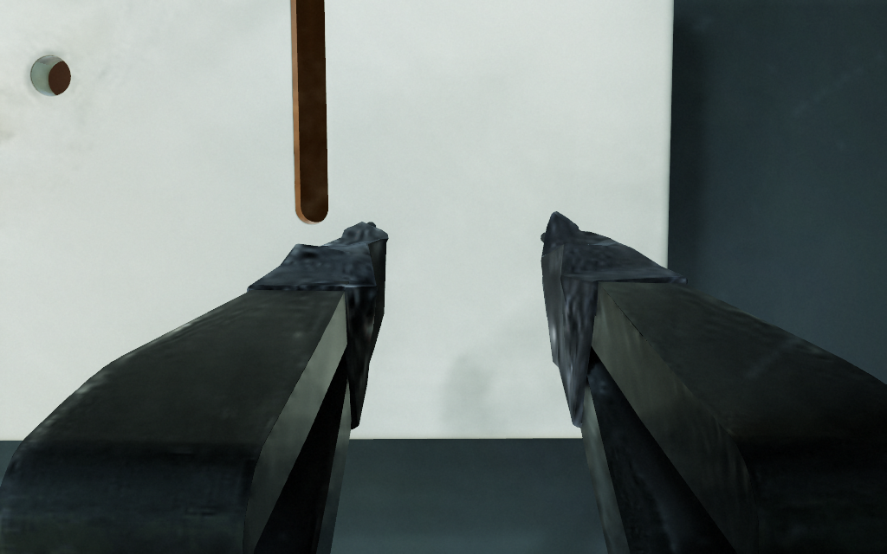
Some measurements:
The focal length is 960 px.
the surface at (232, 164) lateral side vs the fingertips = left
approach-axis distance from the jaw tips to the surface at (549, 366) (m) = 0.025
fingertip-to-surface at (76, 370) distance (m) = 0.098
